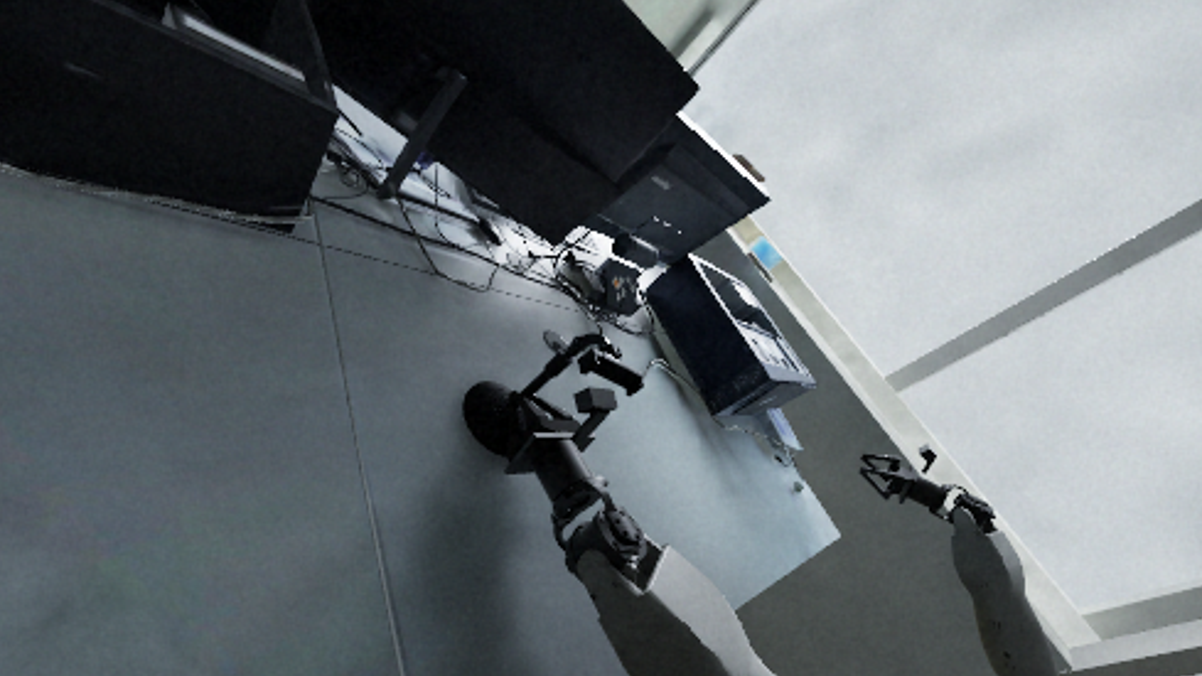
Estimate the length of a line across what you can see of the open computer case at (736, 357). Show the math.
True size ~ 47.2 cm
Edge pixels: (674, 263), (772, 410)
Apparent size = sqrt((772 - 674)**2 + (410 - 263)**2) = 177 px
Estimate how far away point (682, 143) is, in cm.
85.7
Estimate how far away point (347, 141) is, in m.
0.820
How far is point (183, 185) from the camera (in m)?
0.493
